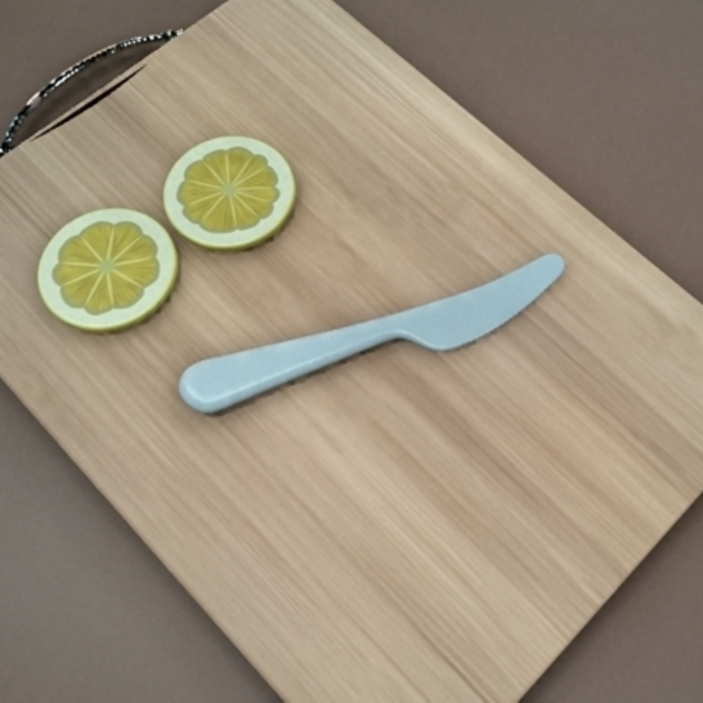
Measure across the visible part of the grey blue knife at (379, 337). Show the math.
Real size ≈ 16.2 cm
Opposite edges: (182, 399), (548, 286)
Size in the image = √((548 - 182)² + (399 - 286)²) = 383 px
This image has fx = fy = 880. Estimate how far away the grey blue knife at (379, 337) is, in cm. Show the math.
Distance = focal length · real size / size in the image = 880 · 16.2 / 383 = 37.2 cm
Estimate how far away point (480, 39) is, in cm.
47.3
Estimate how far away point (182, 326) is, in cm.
38.3
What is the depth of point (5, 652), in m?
0.35
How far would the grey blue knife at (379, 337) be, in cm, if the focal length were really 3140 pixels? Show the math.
Distance = focal length · real size / size in the image = 3140 · 16.2 / 383 = 132.8 cm
